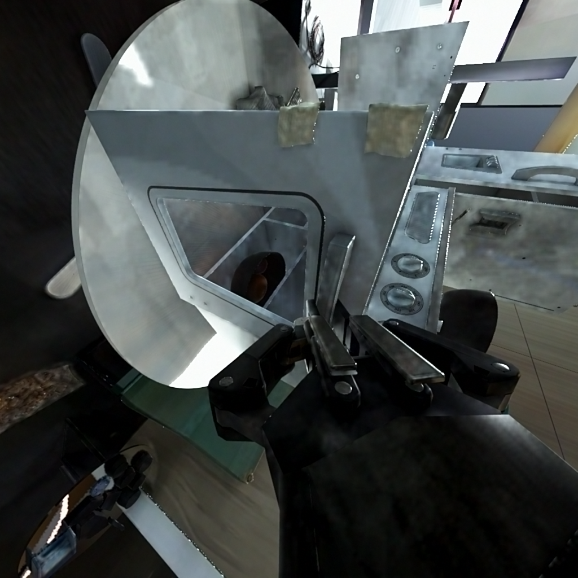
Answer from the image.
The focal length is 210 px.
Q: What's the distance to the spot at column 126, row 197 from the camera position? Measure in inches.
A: 11.9 in
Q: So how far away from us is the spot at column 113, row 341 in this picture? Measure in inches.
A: 13.8 in
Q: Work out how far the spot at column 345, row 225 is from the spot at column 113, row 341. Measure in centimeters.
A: 41.9 cm
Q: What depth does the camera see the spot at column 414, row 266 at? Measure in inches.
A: 13.1 in
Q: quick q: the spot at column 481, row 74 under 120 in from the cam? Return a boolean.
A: true
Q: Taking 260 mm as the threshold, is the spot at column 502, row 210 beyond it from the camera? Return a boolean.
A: true
